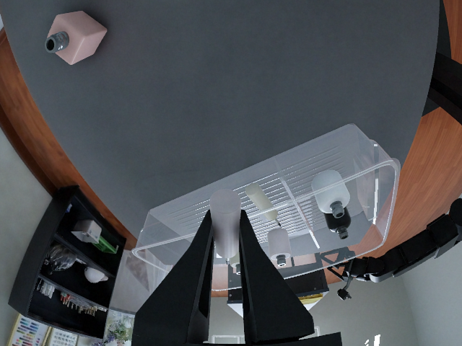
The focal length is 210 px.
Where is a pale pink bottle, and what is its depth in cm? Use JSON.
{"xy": [283, 249], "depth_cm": 25.1}
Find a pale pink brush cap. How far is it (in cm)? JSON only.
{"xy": [228, 243], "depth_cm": 11.7}
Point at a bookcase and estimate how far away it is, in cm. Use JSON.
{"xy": [48, 228], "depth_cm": 101.1}
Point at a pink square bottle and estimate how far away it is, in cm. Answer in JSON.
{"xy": [69, 31], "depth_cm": 7.9}
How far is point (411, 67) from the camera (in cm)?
11.8
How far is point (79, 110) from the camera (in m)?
0.151
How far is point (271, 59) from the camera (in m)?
0.130
